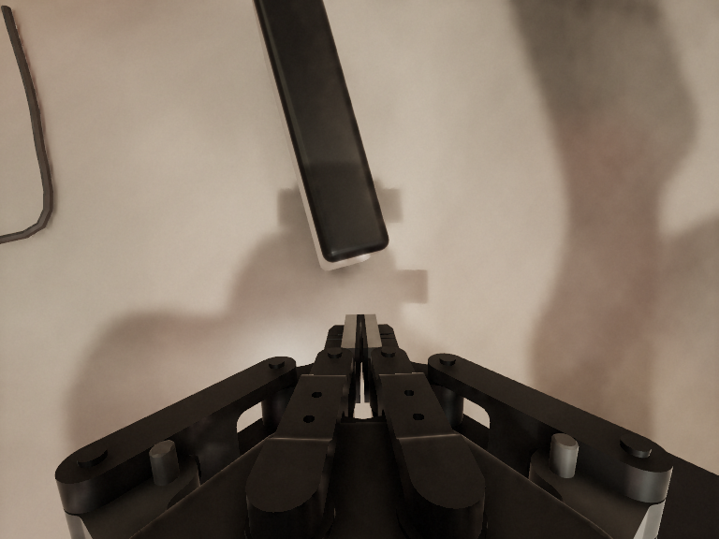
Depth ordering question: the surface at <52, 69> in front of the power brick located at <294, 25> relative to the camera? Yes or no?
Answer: No
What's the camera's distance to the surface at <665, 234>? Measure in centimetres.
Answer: 32 cm
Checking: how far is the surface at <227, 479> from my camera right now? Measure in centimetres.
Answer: 7 cm
